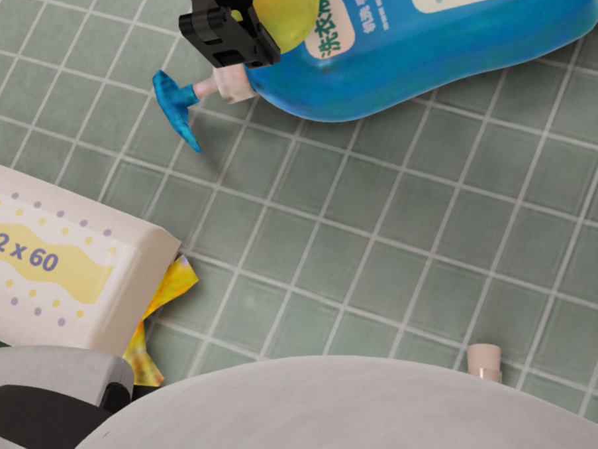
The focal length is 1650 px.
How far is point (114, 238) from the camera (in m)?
1.029
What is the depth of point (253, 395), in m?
0.261
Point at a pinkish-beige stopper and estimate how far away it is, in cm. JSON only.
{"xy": [491, 351], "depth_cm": 93.8}
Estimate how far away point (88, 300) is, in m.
1.015
